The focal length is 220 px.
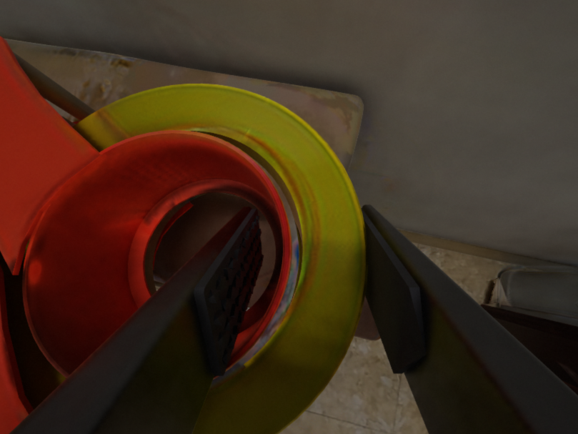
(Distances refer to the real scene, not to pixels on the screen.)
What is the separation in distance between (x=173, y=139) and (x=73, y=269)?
5.7cm

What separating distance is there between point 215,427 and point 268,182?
7.2 centimetres

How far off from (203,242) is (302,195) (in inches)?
4.42

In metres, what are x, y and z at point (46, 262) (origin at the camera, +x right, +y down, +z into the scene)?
(-0.075, 0.014, 0.075)

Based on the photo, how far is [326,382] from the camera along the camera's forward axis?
0.06 metres

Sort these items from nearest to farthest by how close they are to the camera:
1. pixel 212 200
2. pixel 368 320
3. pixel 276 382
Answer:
pixel 276 382, pixel 368 320, pixel 212 200

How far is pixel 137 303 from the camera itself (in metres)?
0.10

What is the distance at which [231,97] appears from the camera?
86 mm

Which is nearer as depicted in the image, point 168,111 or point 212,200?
point 168,111

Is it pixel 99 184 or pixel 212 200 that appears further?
pixel 212 200

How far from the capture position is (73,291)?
0.265 ft

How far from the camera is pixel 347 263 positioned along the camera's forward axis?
6.9 cm

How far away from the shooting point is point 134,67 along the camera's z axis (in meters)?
0.20

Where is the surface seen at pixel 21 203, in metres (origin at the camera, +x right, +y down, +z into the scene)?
(-0.080, -0.004, 0.074)

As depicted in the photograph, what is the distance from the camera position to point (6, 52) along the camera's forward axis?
3.42 inches

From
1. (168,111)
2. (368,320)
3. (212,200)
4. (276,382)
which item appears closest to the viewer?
(276,382)

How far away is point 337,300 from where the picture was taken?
6.7 centimetres

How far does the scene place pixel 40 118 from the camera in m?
0.08

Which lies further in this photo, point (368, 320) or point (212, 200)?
point (212, 200)

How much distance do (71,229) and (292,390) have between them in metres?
0.09

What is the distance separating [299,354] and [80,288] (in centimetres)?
7.9

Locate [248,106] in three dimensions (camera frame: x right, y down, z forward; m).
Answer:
(-0.014, -0.041, 0.084)

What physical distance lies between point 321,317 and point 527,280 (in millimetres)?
891
